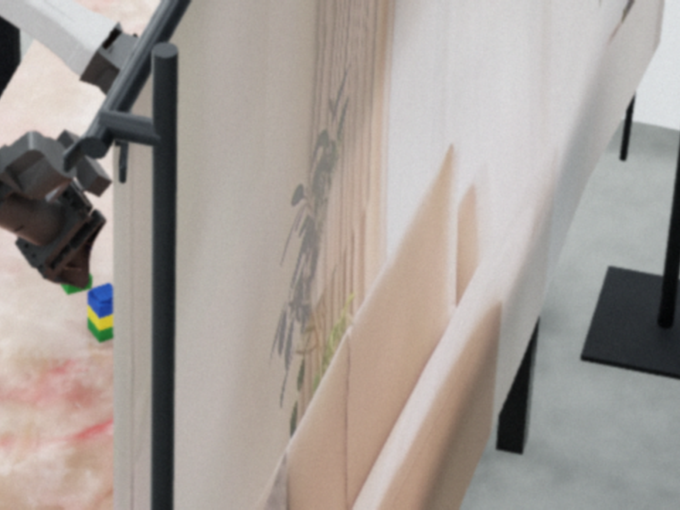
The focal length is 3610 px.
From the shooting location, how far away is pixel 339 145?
3590mm

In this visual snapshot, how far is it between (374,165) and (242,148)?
583 millimetres

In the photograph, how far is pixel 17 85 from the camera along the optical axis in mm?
4721

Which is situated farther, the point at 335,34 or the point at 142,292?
the point at 335,34

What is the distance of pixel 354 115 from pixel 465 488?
93.9 cm

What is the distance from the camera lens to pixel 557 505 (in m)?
5.22

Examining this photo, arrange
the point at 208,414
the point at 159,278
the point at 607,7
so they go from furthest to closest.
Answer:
the point at 607,7 > the point at 208,414 > the point at 159,278

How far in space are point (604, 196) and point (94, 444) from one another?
174.9 centimetres

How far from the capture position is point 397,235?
3.94m

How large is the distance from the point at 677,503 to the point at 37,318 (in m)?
1.25

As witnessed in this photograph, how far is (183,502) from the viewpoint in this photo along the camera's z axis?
3262 mm

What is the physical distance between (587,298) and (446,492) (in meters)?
1.30

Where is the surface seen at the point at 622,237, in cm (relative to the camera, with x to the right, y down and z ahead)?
(44.6, -2.8, 569.2)

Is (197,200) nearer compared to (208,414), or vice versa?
(197,200)

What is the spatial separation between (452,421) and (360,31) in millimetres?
808

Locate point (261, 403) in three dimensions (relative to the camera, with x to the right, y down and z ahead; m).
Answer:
(-0.076, 0.143, 3.484)

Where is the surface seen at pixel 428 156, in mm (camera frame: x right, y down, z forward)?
(99, -110, 4015)

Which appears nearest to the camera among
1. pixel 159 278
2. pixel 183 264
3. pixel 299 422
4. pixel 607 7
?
pixel 159 278

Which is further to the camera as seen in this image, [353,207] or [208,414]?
[353,207]

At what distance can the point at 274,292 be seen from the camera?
344.6cm

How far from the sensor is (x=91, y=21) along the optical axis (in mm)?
4303

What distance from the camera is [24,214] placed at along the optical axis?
413.7cm

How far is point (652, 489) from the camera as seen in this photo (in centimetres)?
525.2
